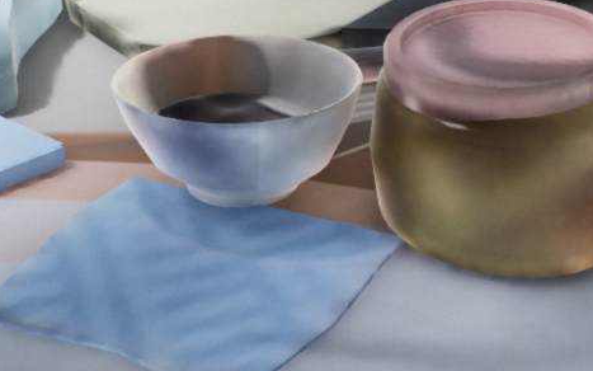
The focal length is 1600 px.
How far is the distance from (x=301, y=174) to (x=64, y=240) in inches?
3.99

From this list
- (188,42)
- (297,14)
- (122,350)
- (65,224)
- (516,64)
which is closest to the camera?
(122,350)

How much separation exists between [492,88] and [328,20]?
229mm

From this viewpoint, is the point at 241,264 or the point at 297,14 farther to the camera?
the point at 297,14

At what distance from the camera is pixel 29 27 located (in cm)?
83.6

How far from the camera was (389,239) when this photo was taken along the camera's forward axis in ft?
2.125

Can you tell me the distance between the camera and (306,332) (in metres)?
0.594

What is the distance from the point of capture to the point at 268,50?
0.723 metres

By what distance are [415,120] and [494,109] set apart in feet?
0.109

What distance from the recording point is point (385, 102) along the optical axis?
0.636 meters

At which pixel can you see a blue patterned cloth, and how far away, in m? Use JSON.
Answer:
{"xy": [122, 267], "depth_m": 0.640}

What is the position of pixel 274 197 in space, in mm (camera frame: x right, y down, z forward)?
(-9, 5, 679)

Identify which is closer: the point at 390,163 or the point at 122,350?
the point at 122,350

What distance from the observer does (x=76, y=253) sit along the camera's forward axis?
2.135ft

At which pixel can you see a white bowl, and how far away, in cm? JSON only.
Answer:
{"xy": [264, 135], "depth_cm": 63.3}

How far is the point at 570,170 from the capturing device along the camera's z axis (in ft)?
1.970

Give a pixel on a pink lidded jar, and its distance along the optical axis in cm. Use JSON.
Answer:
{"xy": [470, 189], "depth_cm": 60.8}

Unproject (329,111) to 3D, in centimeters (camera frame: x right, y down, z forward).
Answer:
(1.3, -3.0, 64.3)

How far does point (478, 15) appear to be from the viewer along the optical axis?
26.50 inches

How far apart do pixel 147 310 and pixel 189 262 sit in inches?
1.41
